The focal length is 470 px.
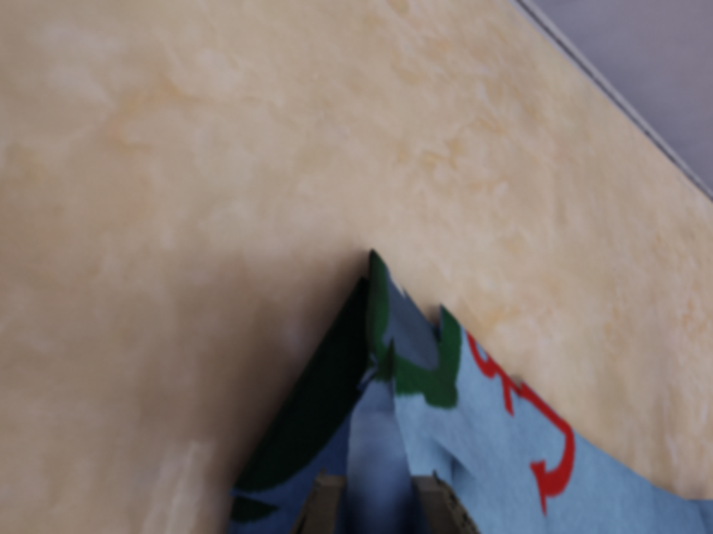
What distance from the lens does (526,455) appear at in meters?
0.247

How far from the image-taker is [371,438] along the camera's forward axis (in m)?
0.104

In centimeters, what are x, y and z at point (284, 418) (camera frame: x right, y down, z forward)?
(-2.5, 5.2, 18.7)

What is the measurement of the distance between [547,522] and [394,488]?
0.193 m

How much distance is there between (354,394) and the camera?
0.681 ft

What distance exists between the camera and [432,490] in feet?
0.301

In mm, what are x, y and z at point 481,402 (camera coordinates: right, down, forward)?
(60, 59, 231)

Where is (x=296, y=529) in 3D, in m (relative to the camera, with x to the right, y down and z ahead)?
(-0.008, 0.035, 0.072)

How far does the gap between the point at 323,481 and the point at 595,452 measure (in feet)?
0.892

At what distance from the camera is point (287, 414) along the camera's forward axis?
18.8cm

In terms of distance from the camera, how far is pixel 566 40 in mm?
404

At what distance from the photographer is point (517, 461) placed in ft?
0.777

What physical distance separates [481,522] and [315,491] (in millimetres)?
122

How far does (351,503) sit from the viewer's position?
9.9cm

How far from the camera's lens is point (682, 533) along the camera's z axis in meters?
0.350
